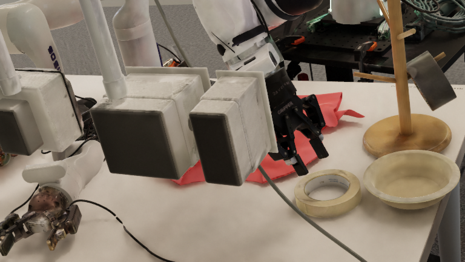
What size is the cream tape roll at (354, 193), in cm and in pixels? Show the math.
Physical span ≈ 11.3 cm
Edges: (295, 198), (360, 188)
Apparent span = sqrt((360 - 295)^2 + (198 - 188)^2) = 66 px
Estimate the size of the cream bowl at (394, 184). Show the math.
Physical span ≈ 15.7 cm
Edges: (363, 179), (459, 179)
Apparent span = 459 - 363 = 96 px
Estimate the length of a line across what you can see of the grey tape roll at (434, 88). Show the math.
Physical span ≈ 10.1 cm
Edges: (415, 57), (444, 104)
Apparent span = sqrt((444 - 415)^2 + (104 - 57)^2) = 55 px
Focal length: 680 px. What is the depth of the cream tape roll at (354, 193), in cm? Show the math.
Distance = focal length * physical span / apparent span = 680 * 11.3 / 66 = 116.4 cm
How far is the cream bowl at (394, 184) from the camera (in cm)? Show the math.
Distance = focal length * physical span / apparent span = 680 * 15.7 / 96 = 111.2 cm
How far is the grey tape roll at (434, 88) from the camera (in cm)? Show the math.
Distance = focal length * physical span / apparent span = 680 * 10.1 / 55 = 124.9 cm
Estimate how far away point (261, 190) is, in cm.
127.4
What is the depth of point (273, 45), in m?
1.101
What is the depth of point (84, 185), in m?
1.415
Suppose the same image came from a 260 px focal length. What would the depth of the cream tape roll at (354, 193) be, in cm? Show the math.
Distance = focal length * physical span / apparent span = 260 * 11.3 / 66 = 44.5 cm
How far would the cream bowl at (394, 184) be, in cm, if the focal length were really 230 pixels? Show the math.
Distance = focal length * physical span / apparent span = 230 * 15.7 / 96 = 37.6 cm
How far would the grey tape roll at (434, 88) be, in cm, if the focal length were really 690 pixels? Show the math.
Distance = focal length * physical span / apparent span = 690 * 10.1 / 55 = 126.7 cm
